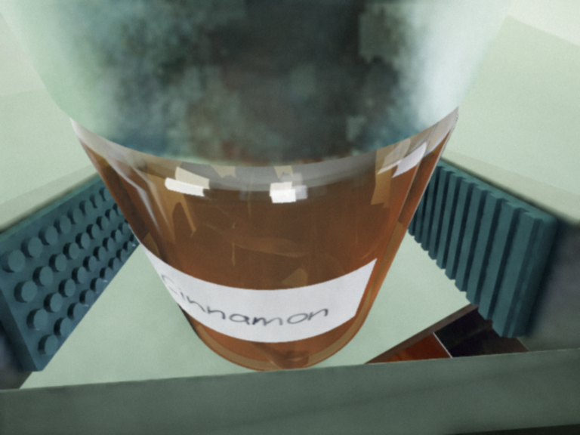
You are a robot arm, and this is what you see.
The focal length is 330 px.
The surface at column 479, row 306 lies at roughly 61mm from the camera.
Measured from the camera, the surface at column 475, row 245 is 64mm away.
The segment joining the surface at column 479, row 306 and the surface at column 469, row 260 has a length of 9mm.
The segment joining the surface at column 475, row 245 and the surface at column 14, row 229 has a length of 78mm.
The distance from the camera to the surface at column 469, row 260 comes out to 65mm.
